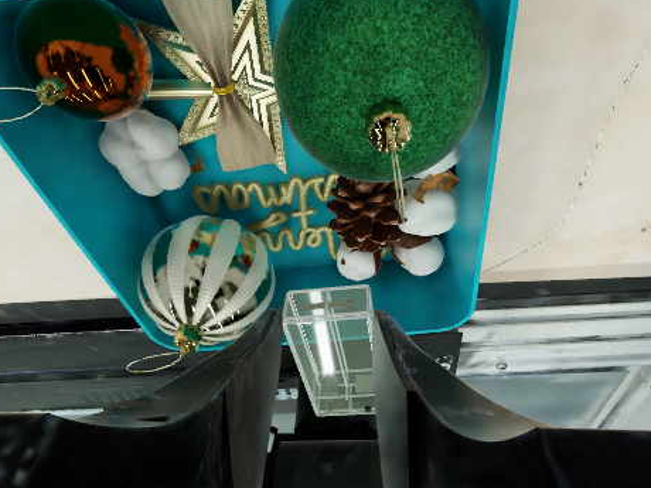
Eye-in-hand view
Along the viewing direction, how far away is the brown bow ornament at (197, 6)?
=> 0.168 m or so.
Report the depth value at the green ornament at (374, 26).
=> It's roughly 0.117 m from the lens.
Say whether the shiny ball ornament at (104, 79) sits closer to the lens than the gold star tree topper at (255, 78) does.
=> Yes
